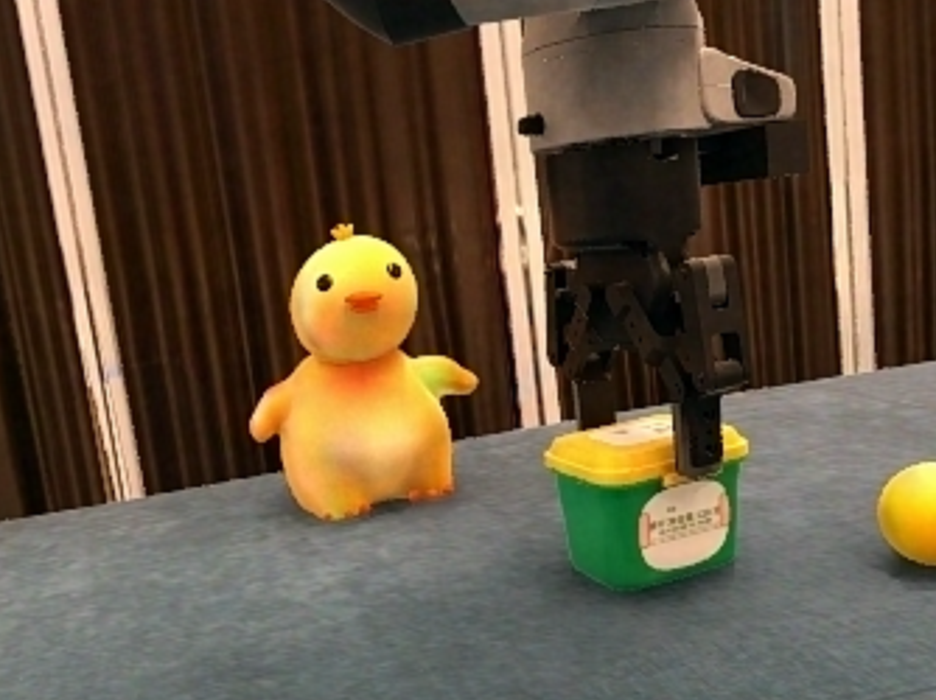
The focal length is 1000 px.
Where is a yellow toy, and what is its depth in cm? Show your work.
Position in the image: (340, 407)
Endpoints: (332, 517), (411, 268)
Span in pixels = √((411 - 332)² + (517 - 268)²) = 261 px
Real span ≈ 18.3 cm
Depth = focal length × real span / span in pixels = 1000 × 18.3 / 261 = 70.1 cm
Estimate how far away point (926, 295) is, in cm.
131.1
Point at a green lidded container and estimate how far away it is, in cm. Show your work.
Position in the image: (696, 513)
Endpoints: (566, 530), (736, 518)
Span in pixels = √((736 - 566)² + (530 - 518)²) = 170 px
Real span ≈ 8.7 cm
Depth = focal length × real span / span in pixels = 1000 × 8.7 / 170 = 51.2 cm
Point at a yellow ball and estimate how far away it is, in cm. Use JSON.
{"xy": [923, 522], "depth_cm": 47.3}
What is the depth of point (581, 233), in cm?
48.1
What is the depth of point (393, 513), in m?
0.70
